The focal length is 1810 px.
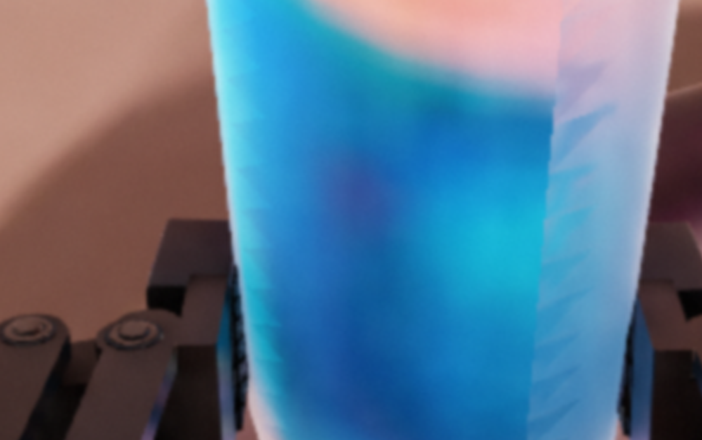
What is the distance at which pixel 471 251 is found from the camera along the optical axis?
0.514 feet

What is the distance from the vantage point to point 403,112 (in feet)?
0.476

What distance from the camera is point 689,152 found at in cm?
24.5

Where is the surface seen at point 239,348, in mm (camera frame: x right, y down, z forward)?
(-11, 13, 189)

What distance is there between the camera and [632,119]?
0.153 metres

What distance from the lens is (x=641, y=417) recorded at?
18.0cm

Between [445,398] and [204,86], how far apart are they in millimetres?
78

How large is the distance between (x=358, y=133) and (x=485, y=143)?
0.011 metres

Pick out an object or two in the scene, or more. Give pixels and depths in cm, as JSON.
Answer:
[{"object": "blue cylinder", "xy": [450, 93], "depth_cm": 14.3}]

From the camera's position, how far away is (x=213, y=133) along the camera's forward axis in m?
0.244

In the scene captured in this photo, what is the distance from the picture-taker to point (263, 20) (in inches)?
5.78

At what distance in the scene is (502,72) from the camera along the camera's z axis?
141mm

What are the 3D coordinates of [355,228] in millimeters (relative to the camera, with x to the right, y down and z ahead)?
(0, 1, 158)
